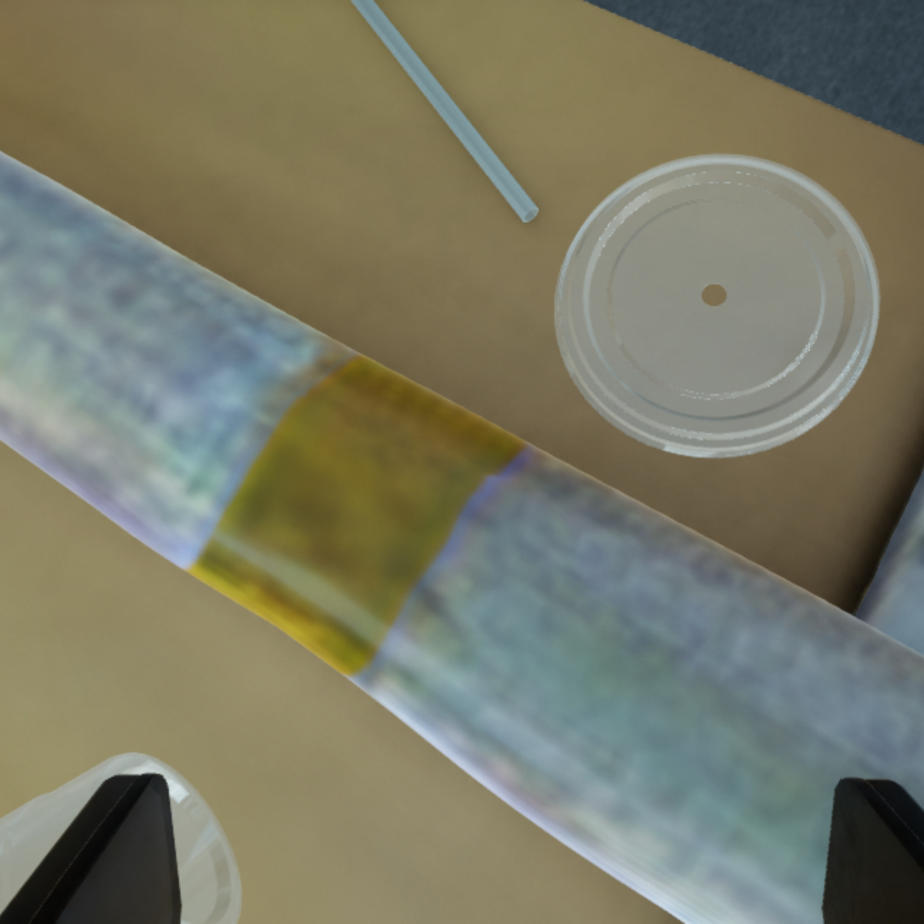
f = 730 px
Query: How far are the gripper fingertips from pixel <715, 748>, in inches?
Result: 2.1
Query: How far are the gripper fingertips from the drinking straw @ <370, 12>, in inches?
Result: 10.1
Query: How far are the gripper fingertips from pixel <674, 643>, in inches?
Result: 2.1
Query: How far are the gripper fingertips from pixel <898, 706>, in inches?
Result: 3.1
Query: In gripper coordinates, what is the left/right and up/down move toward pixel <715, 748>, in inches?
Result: 1.6 right / 0.5 down
